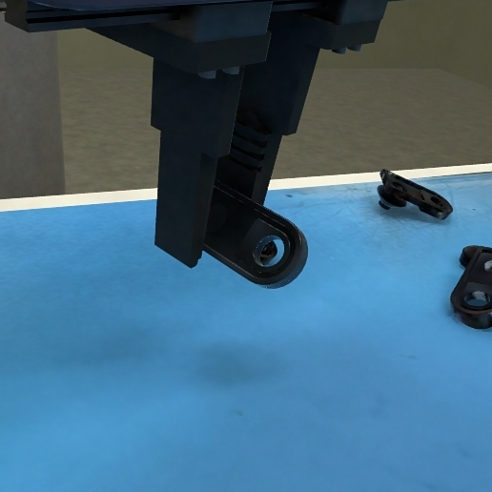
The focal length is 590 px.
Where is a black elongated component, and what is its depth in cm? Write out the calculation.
Location: (239, 224)
Edges: (233, 270), (267, 208)
Apparent size = √((267 - 233)² + (270 - 208)²) = 71 px
Real size ≈ 2.1 cm
Distance = focal length · real size / apparent size = 590 · 2.1 / 71 = 17.5 cm
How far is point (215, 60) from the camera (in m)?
0.123
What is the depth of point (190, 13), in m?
0.115
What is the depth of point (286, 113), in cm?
16.7
